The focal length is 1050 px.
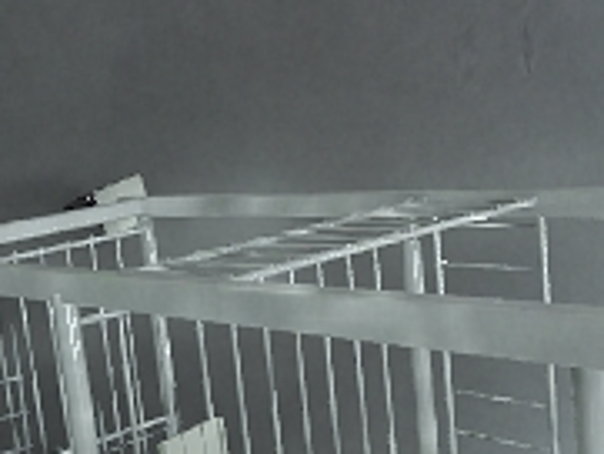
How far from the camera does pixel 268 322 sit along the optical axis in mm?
384

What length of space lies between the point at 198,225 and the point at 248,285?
2.012ft

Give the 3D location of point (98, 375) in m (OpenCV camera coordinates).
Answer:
(-0.183, 0.133, 0.927)

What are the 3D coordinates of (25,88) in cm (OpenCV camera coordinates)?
(-23.2, -11.6, 87.2)

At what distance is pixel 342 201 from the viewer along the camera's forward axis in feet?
2.27

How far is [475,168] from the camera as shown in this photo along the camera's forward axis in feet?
4.24

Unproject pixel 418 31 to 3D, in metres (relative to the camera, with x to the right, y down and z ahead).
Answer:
(0.125, -0.214, 1.215)

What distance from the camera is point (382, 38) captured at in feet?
3.85

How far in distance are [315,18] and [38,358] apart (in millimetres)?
458

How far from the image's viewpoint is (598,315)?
29.4 cm

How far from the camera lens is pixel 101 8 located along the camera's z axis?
924 mm

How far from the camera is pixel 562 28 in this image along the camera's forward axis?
1.41m

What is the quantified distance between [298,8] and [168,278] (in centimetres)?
70.0

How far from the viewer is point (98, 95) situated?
3.027 feet

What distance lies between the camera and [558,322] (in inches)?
11.81
